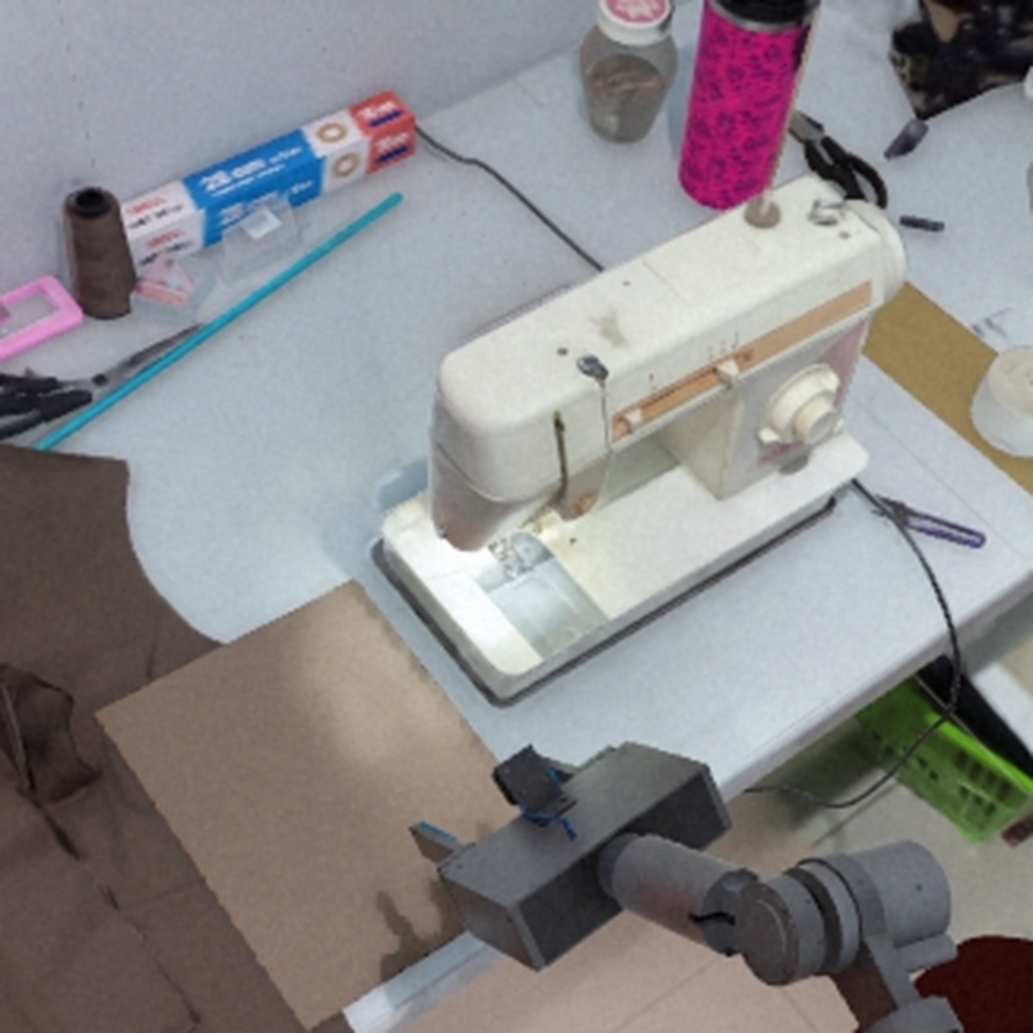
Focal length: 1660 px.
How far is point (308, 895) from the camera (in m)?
1.18
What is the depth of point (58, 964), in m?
1.14
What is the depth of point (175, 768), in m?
1.22
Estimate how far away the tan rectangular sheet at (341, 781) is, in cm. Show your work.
Real span ≈ 22.6 cm
Edges: (203, 874), (454, 706)
Apparent span = √((454 − 203)² + (874 − 706)²) = 302 px
Distance from the camera = focal length × real span ÷ apparent span = 1660 × 22.6 ÷ 302 = 124.2 cm
